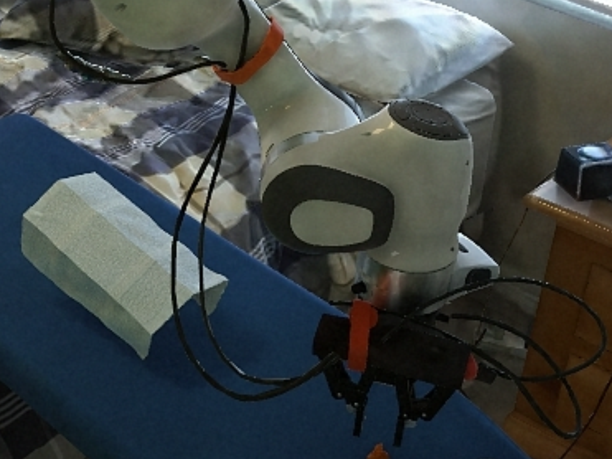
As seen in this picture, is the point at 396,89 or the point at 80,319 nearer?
the point at 80,319

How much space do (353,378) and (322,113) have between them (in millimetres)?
379

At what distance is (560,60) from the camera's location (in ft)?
8.607

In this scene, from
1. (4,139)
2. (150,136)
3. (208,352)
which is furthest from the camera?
(150,136)

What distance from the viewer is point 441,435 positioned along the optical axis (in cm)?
123.7

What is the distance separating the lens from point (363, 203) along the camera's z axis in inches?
38.12

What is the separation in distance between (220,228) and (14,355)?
71.4 cm

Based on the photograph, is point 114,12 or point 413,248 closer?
point 114,12

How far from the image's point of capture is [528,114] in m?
2.732

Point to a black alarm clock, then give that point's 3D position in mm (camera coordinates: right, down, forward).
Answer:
(604,177), at (534, -93, 2152)

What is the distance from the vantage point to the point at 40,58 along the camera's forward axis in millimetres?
2349

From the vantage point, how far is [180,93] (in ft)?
7.491

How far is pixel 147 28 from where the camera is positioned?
2.915ft

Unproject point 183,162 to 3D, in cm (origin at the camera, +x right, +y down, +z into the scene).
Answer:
(-21.5, -11.8, 207.7)

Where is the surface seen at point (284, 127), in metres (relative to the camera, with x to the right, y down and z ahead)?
(-0.019, -0.089, 1.034)

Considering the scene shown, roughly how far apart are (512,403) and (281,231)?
1.817 m

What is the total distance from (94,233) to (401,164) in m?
0.479

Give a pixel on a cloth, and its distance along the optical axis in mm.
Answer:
(75,223), 1335 mm

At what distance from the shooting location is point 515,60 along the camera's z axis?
8.868ft
